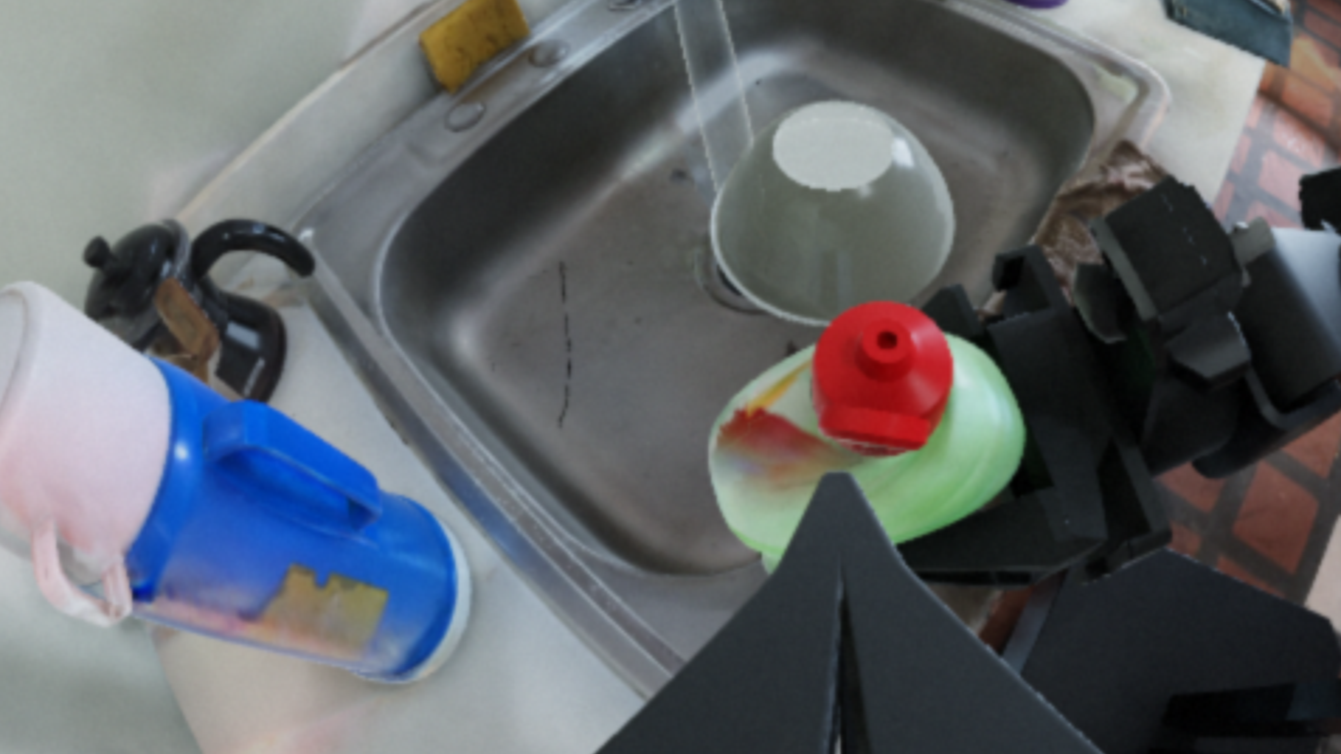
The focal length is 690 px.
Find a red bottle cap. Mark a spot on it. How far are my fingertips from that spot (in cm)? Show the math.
Where the fingertips would meet: at (837, 499), depth ≈ 11.0 cm
Red bottle cap: at (895, 384), depth ≈ 12.3 cm
Ahead = object depth − fingertip depth = 12.3 − 11.0 = 1.3 cm
Right of the fingertips ≈ 1.2 cm
Down from the fingertips ≈ -1.7 cm
Total distance = √(ahead² + right² + down²) = √(1.3² + 1.2² + (-1.7)²) = 2.5 cm
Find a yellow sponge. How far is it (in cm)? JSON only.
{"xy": [462, 54], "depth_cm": 58.6}
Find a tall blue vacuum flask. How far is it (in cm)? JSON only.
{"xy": [209, 558], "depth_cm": 17.4}
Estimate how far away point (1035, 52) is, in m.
0.58
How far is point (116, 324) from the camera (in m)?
0.31
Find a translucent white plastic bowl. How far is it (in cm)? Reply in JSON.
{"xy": [808, 195], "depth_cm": 53.9}
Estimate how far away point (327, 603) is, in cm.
23.5
